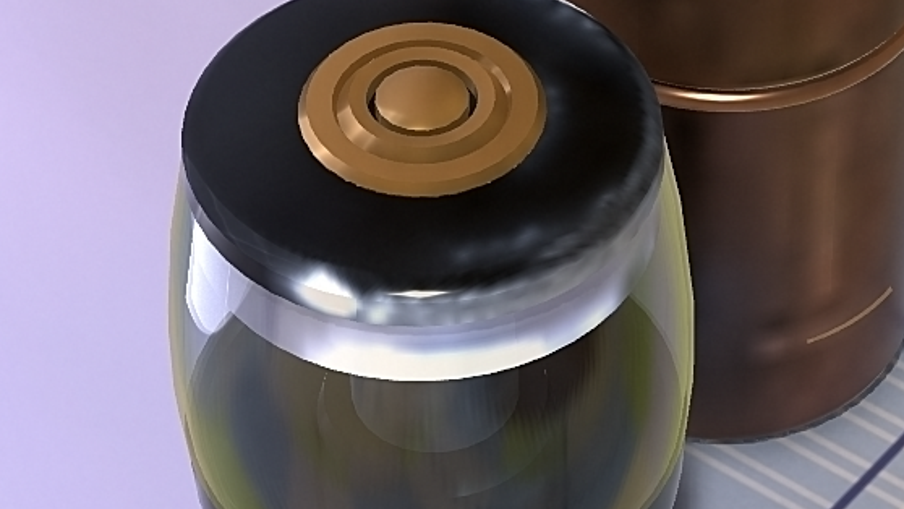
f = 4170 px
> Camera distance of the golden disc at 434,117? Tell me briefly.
The golden disc at 434,117 lies at roughly 97 centimetres from the camera.
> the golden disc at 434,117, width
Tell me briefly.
The width of the golden disc at 434,117 is 6 centimetres.
